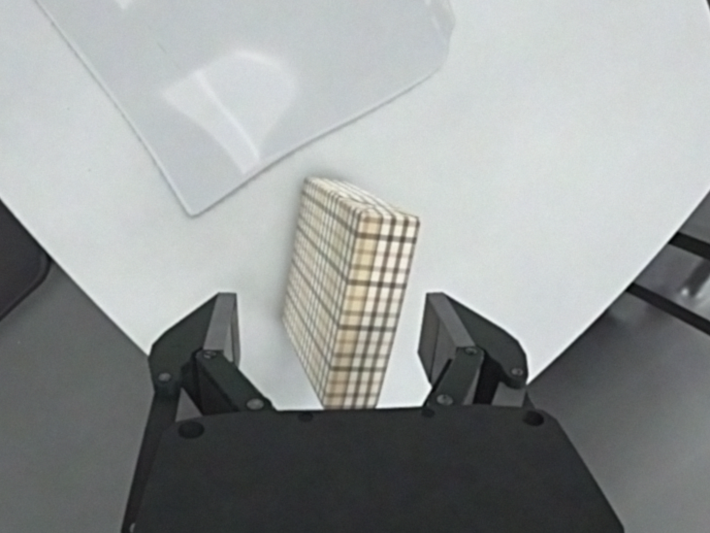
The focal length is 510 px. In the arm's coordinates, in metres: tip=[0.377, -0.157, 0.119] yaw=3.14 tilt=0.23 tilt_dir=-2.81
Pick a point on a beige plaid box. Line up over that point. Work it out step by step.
Beige plaid box: at (324, 283)
Where the gripper would land: (266, 225)
Offset right in the image ≈ 0.017 m
Offset up in the image ≈ -0.013 m
Image right, in the arm's axes = (cos(yaw), sin(yaw)) = (cos(3.14), sin(3.14)) = (-1.000, 0.002)
Image up, in the arm's axes = (-sin(yaw), cos(yaw)) = (-0.002, -1.000)
Move = offset right × image right + offset up × image up = 0.017 × (-1.000, 0.002) + (-0.013) × (-0.002, -1.000) = (-0.017, 0.013) m
New position = tip + move = (0.377, -0.157) + (-0.017, 0.013) = (0.360, -0.144) m
Distance to move = √((-0.017)² + 0.013²) = 0.021 m
Lined up before the move (within 0.02 m)? 0.021 ≥ 0.02, so no
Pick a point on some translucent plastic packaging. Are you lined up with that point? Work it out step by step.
Translucent plastic packaging: at (231, 73)
Where the gripper would land: (266, 225)
Offset right in the image ≈ -0.020 m
Offset up in the image ≈ 0.093 m
Image right, in the arm's axes = (cos(yaw), sin(yaw)) = (cos(3.14), sin(3.14)) = (-1.000, 0.002)
Image up, in the arm's axes = (-sin(yaw), cos(yaw)) = (-0.002, -1.000)
Move = offset right × image right + offset up × image up = -0.020 × (-1.000, 0.002) + 0.093 × (-0.002, -1.000) = (0.020, -0.093) m
New position = tip + move = (0.377, -0.157) + (0.020, -0.093) = (0.397, -0.250) m
Distance to move = √(0.020² + (-0.093)²) = 0.095 m
Lined up (within 0.02 m)? 0.095 ≥ 0.02, so no
